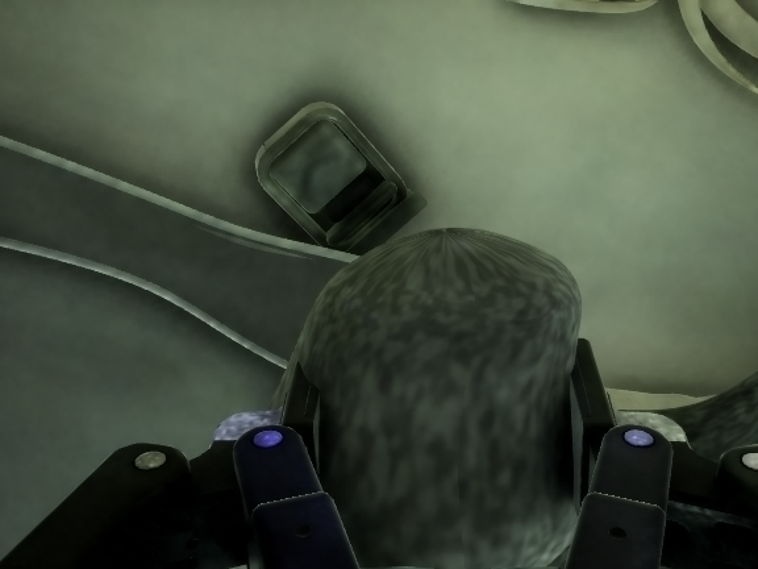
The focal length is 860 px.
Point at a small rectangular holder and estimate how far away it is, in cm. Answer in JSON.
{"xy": [362, 207], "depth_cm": 31.4}
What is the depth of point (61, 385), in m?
0.271
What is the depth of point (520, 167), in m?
0.339
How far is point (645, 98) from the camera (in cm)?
34.0
